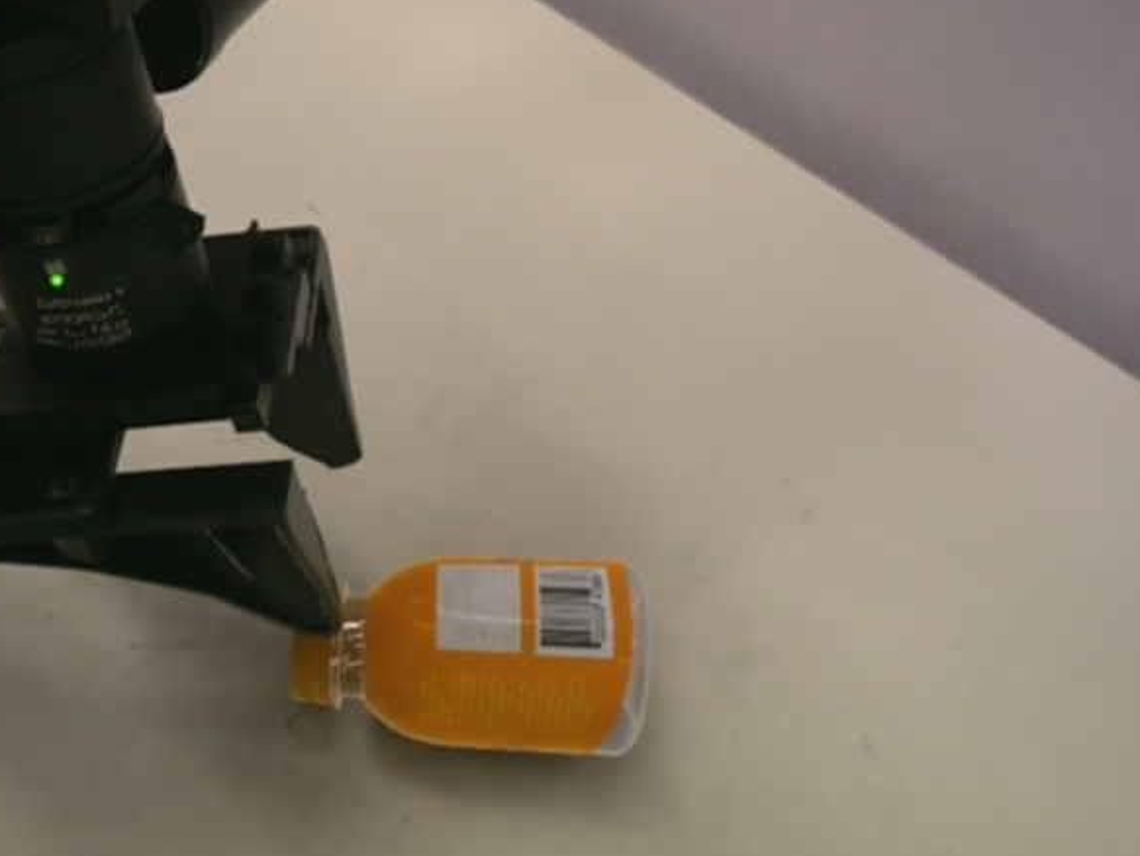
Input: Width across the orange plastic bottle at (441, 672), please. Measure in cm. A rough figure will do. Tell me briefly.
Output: The orange plastic bottle at (441, 672): about 6 cm.
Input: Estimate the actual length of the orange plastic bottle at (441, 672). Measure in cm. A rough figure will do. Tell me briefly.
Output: Maybe 11 cm.
